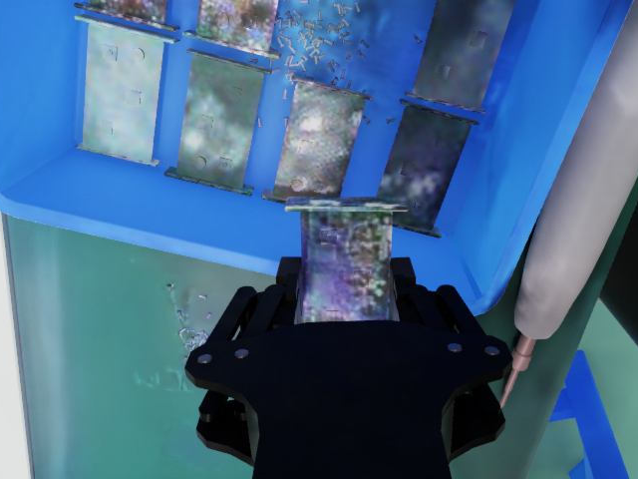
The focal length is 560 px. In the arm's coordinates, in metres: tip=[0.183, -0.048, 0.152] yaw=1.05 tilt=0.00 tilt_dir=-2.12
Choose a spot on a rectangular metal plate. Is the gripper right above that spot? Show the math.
Rectangular metal plate: pixel (461, 79)
Going straight down, the gripper lands at: (344, 199)
Error right in the picture: about 0.055 m
Error up in the picture: about 0.064 m
Picture right, in the arm's axes = (cos(yaw), sin(yaw)) = (cos(1.05), sin(1.05)) = (0.498, 0.867)
Picture up, in the arm's axes = (-sin(yaw), cos(yaw)) = (-0.867, 0.498)
Move = error right * picture right + error up * picture up = 0.055 * (0.498, 0.867) + 0.064 * (-0.867, 0.498) = (-0.028, 0.080) m
Goal = tip + move = (0.183, -0.048) + (-0.028, 0.080) = (0.155, 0.032) m
Distance to move = sqrt((-0.028)^2 + 0.080^2) = 0.085 m
Lined up (within 0.02 m)? 0.085 >= 0.02, so no
